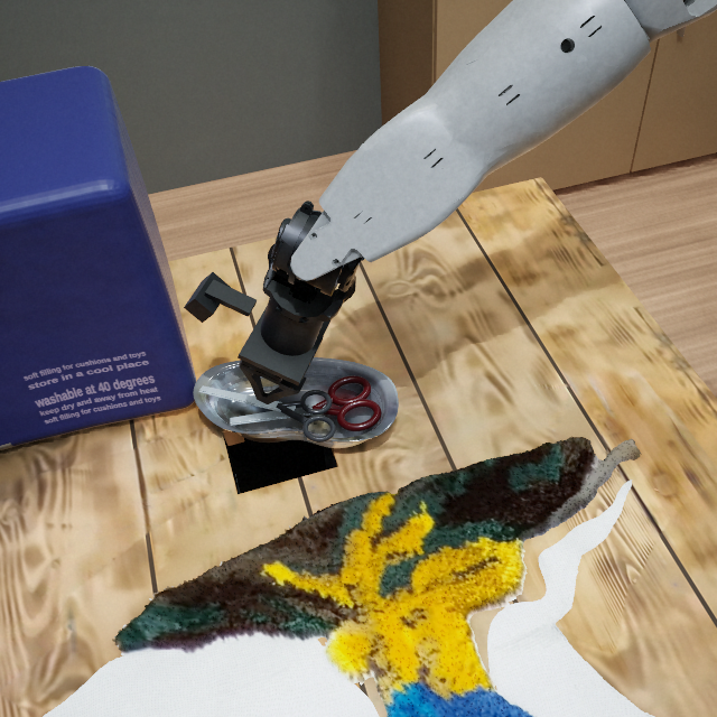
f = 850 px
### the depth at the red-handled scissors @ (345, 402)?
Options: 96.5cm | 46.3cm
96.5cm

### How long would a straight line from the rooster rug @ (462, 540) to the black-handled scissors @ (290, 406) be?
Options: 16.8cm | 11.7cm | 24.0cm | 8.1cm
24.0cm

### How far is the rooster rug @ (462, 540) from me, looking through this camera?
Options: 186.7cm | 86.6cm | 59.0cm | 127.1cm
86.6cm

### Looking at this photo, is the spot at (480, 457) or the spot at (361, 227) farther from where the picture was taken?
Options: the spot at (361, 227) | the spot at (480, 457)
the spot at (480, 457)

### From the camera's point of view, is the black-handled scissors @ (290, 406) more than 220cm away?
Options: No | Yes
No

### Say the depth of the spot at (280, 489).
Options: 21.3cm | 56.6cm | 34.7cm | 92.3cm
92.3cm

